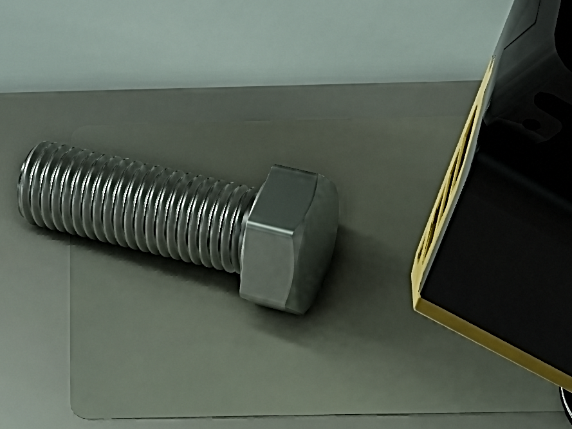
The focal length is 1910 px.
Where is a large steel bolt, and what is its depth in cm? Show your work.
Position in the image: (84, 202)
Edge pixels: (20, 170), (333, 250)
Size in the image = sqrt((333 - 20)**2 + (250 - 170)**2) = 323 px
True size ~ 7.1 cm
Distance = focal length * true size / size in the image = 1910 * 7.1 / 323 = 42.0 cm
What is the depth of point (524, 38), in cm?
25.3
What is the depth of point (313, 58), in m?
0.476
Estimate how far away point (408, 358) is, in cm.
40.9
